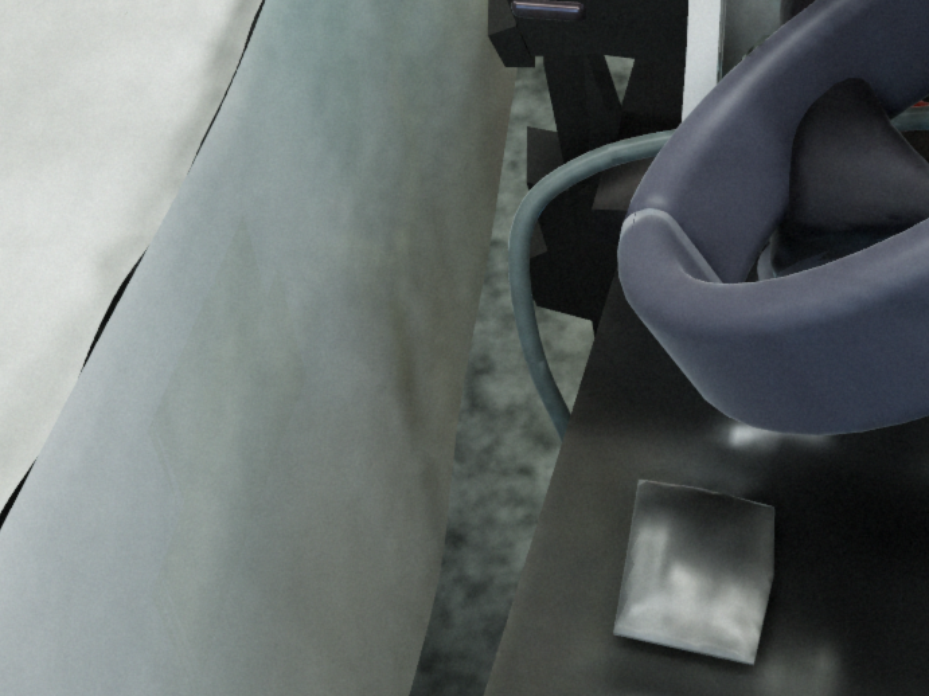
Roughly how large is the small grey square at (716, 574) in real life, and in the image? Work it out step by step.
Real size ≈ 3.2 cm
Edges: (626, 556), (771, 585)
Size in the image = √((771 - 626)² + (585 - 556)²) = 148 px
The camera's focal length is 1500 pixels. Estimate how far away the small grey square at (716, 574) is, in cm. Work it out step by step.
Depth = focal length × real size / size in the image = 1500 × 3.2 / 148 = 32.4 cm
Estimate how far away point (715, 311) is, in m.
0.19
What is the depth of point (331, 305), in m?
0.45
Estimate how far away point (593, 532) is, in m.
0.34
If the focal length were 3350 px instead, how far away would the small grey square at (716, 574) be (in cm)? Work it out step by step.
Depth = focal length × real size / size in the image = 3350 × 3.2 / 148 = 72.4 cm
